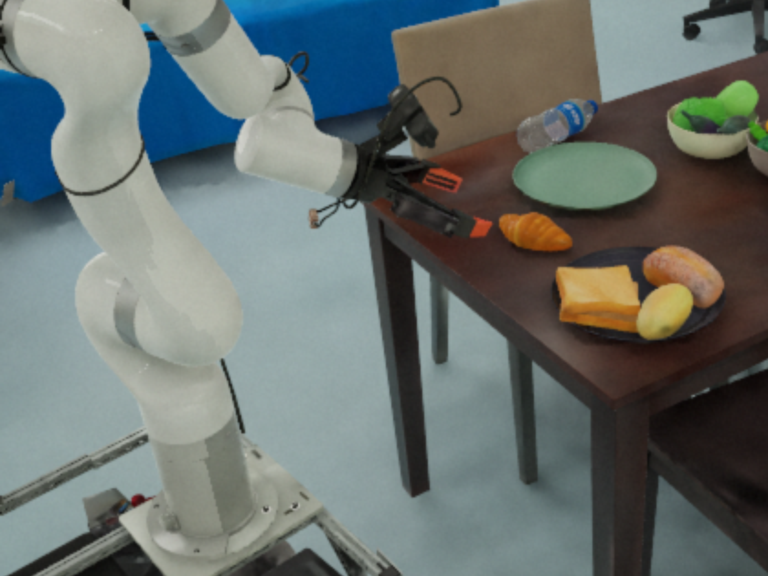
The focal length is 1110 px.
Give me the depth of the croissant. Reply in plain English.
The croissant sits about 1.83m away.
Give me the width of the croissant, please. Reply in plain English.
0.07m wide.
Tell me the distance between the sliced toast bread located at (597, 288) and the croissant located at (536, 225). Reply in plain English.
They're about 0.23m apart.
